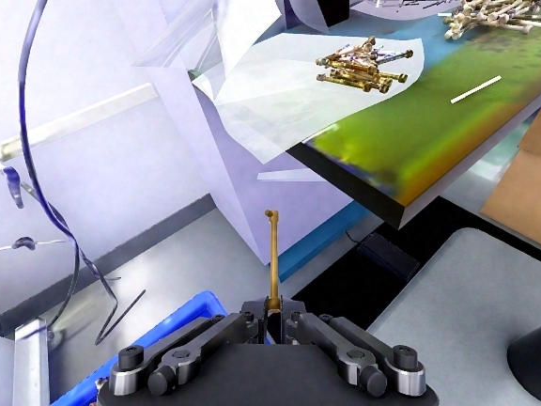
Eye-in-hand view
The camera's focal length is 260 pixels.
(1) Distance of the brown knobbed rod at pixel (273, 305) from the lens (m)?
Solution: 0.174 meters
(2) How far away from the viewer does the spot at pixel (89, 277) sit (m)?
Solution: 1.212 meters
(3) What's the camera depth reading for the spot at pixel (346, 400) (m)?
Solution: 0.066 meters
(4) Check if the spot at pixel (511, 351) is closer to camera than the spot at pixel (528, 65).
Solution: no
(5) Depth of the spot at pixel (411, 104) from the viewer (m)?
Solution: 0.292 meters
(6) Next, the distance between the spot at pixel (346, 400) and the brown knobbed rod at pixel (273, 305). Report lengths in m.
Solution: 0.110 meters
